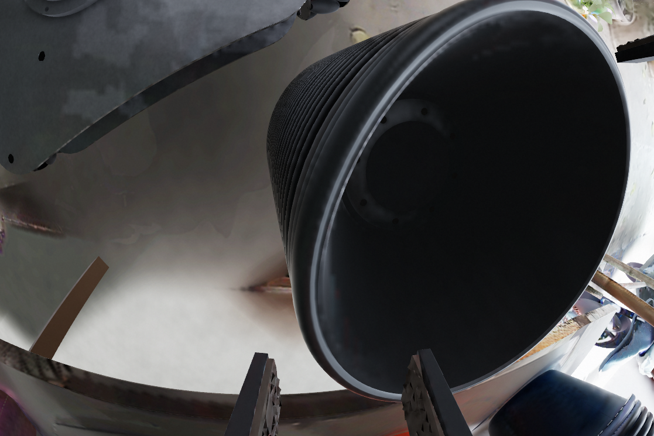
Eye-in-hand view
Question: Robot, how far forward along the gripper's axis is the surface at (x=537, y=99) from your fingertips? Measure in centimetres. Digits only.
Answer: 15.9

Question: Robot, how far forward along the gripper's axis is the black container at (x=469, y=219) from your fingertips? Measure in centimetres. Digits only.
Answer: 24.7

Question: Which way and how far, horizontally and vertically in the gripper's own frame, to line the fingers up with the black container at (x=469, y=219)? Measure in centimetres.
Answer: right: 16.7 / down: 3.6

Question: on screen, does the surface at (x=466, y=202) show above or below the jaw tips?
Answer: above

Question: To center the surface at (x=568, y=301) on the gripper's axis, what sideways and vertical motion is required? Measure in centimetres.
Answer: right: 23.0 / down: 7.9

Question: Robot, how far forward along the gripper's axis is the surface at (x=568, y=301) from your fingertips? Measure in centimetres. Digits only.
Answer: 11.1

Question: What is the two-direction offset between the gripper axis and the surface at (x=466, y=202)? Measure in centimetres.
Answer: right: 16.7 / down: 1.9

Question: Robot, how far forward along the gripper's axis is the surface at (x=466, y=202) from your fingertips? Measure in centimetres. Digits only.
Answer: 26.3

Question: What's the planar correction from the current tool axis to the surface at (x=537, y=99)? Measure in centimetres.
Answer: right: 18.4 / up: 10.6

